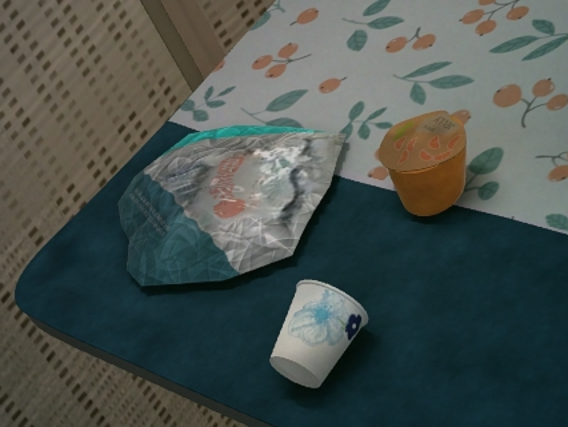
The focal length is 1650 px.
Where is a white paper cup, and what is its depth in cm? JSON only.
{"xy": [335, 320], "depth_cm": 133.7}
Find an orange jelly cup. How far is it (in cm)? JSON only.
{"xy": [424, 183], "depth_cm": 142.0}
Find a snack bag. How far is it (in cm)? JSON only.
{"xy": [194, 219], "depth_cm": 153.6}
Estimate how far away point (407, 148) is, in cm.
144.2
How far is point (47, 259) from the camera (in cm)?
164.4
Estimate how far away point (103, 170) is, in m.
1.930
